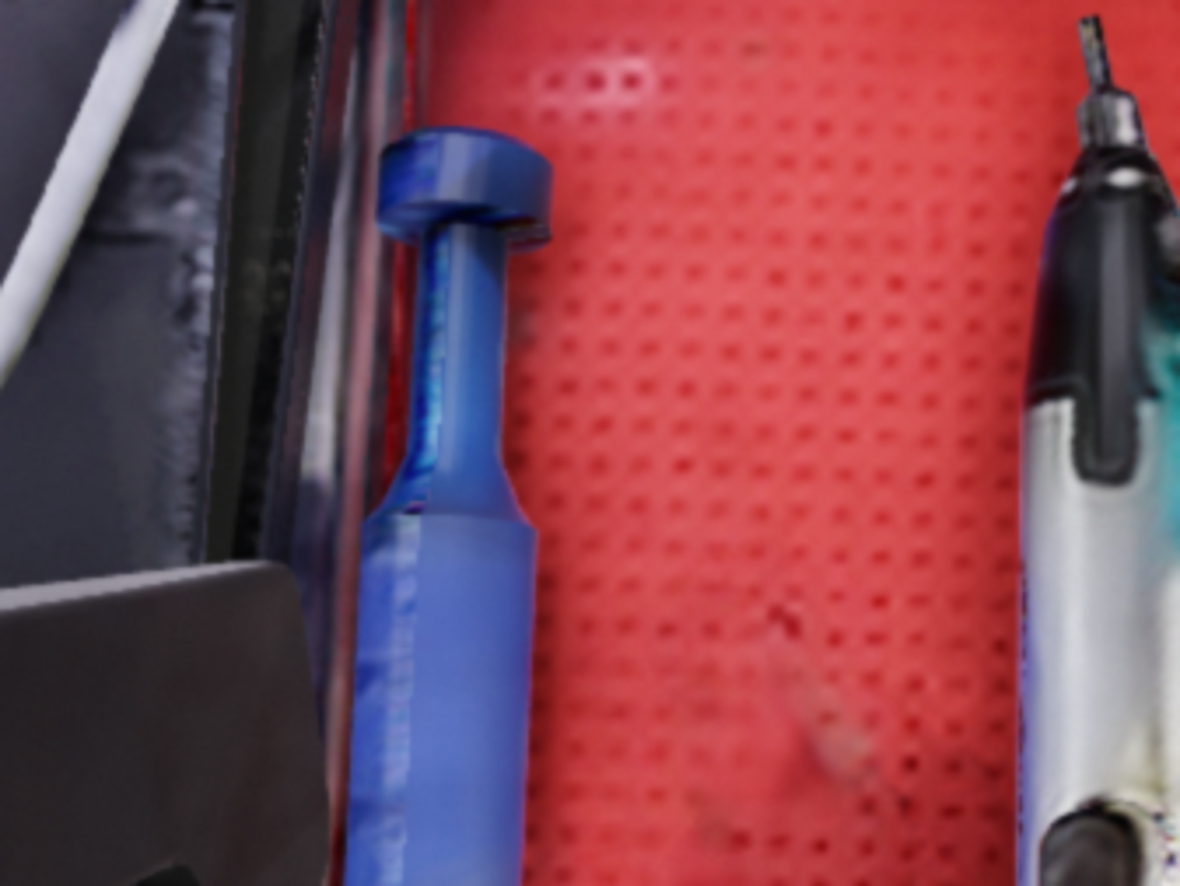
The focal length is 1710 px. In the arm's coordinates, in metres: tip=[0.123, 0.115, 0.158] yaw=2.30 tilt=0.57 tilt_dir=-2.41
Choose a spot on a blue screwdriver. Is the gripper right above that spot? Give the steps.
Blue screwdriver: at (470, 562)
Spot straight below the gripper: (921, 755)
Error right in the image ≈ -0.041 m
Error up in the image ≈ 0.017 m
Image right, in the arm's axes = (cos(yaw), sin(yaw)) = (cos(2.30), sin(2.30)) = (-0.666, 0.746)
Image up, in the arm's axes = (-sin(yaw), cos(yaw)) = (-0.746, -0.666)
Move = error right × image right + error up × image up = -0.041 × (-0.666, 0.746) + 0.017 × (-0.746, -0.666) = (0.015, -0.042) m
New position = tip + move = (0.123, 0.115) + (0.015, -0.042) = (0.138, 0.073) m
Length of the move = √(0.015² + (-0.042)²) = 0.045 m
Lined up (within 0.02 m)? 0.045 ≥ 0.02, so no
